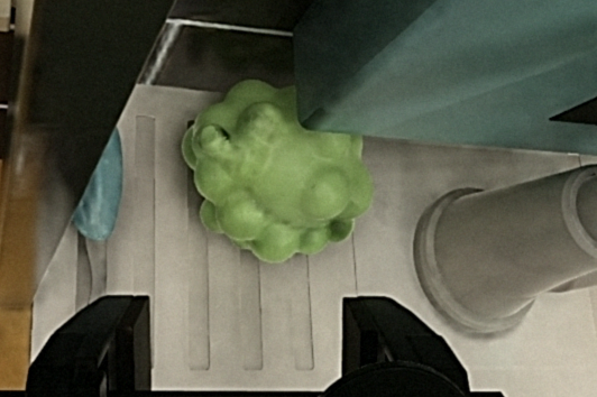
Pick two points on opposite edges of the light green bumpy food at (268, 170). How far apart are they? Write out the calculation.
Physical size ≈ 6.2 cm
Edges: (197, 116), (351, 233)
Size in pixels = √((351 - 197)² + (233 - 116)²) = 193 px
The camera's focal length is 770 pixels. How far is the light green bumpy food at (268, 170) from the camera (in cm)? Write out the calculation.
Distance = focal length · physical size / size in pixels = 770 · 6.2 / 193 = 24.7 cm
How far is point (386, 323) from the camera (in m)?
0.163
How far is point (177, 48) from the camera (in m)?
0.236
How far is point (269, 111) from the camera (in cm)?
22.3
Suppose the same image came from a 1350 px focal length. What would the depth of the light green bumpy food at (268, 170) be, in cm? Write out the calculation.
Distance = focal length · physical size / size in pixels = 1350 · 6.2 / 193 = 43.4 cm
